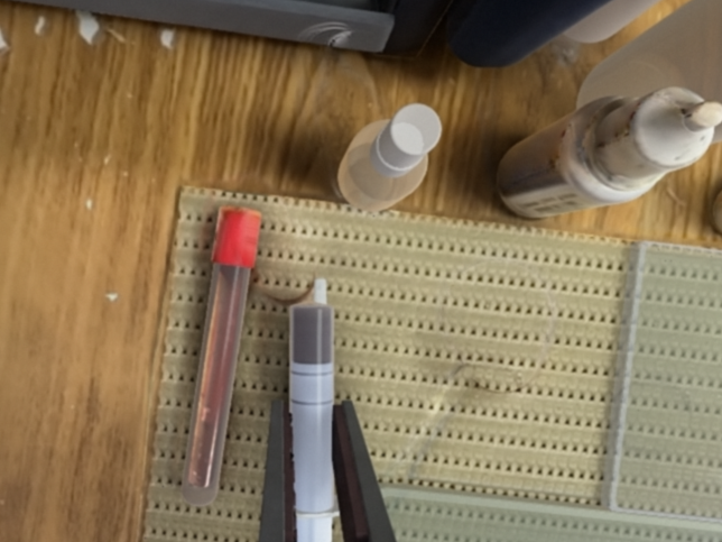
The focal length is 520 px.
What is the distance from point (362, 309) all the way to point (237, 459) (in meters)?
0.073

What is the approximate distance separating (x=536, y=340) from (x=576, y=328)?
16mm

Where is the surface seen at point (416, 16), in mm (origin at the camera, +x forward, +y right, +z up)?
(172, 16, 80)

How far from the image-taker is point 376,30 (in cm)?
17.0

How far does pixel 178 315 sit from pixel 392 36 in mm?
124

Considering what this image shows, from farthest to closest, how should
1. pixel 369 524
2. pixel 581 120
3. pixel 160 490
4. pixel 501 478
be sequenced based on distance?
1. pixel 501 478
2. pixel 160 490
3. pixel 581 120
4. pixel 369 524

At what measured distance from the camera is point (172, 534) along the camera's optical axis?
0.590 ft

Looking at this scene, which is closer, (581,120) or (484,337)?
(581,120)

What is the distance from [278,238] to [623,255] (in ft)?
0.418

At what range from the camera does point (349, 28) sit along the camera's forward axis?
0.555ft

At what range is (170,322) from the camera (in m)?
0.181

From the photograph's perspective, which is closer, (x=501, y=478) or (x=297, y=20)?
(x=297, y=20)

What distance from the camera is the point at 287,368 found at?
0.617ft

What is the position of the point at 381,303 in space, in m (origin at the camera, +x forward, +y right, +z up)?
(0.194, 0.006, -0.012)

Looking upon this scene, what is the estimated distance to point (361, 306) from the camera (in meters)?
0.193

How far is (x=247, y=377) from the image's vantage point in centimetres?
18.6

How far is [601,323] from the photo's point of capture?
20.7 cm

